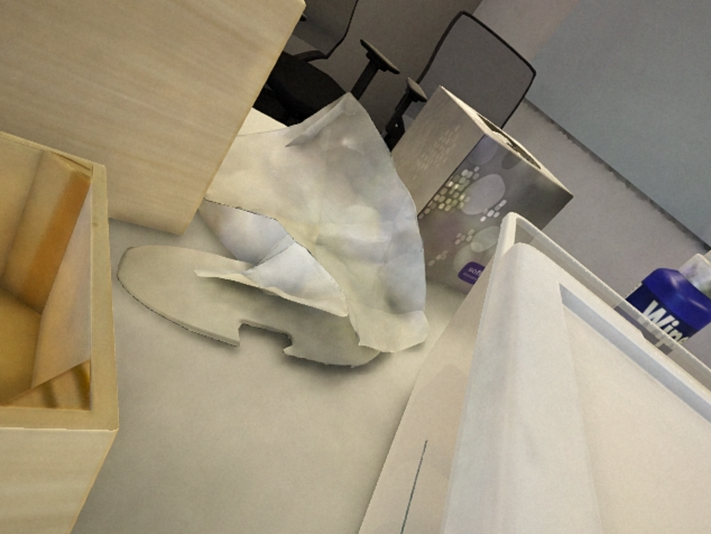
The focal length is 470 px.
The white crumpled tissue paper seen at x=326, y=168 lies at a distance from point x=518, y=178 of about 15.7 cm.
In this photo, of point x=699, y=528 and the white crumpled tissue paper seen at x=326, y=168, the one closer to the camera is point x=699, y=528.
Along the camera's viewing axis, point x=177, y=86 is 22.0 cm out.
